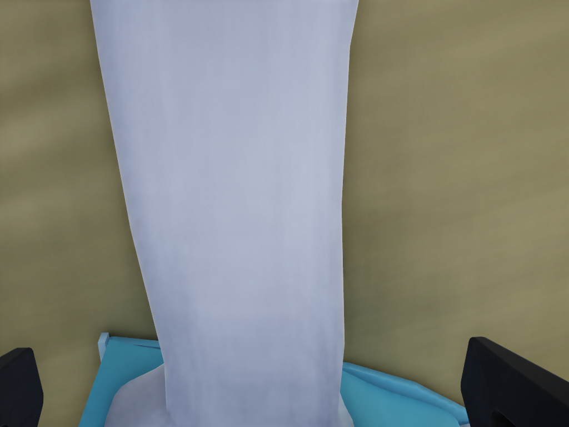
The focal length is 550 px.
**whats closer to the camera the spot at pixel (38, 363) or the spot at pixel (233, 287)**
the spot at pixel (233, 287)

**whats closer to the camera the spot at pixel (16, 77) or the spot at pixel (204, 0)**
the spot at pixel (204, 0)

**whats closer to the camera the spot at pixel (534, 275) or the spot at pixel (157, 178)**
the spot at pixel (157, 178)

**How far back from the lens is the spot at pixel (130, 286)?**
5.6 inches

